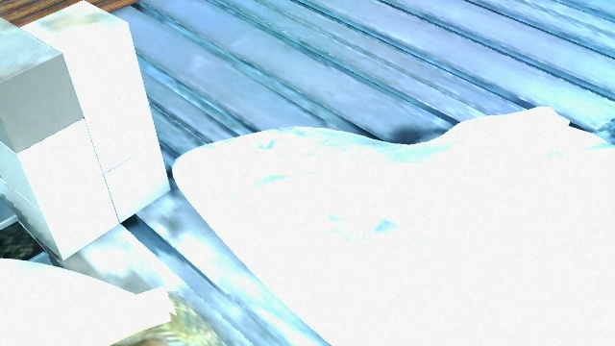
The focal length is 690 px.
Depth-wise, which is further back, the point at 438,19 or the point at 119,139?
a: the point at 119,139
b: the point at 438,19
b
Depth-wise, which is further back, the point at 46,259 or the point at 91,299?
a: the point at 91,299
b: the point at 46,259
b
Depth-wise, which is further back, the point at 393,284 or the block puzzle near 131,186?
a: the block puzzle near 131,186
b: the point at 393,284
a
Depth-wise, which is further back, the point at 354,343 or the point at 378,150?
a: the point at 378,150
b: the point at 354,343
a
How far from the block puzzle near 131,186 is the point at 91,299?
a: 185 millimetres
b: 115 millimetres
b
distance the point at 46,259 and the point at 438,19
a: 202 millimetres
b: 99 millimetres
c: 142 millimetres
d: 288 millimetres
d
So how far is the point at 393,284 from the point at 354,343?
29 millimetres
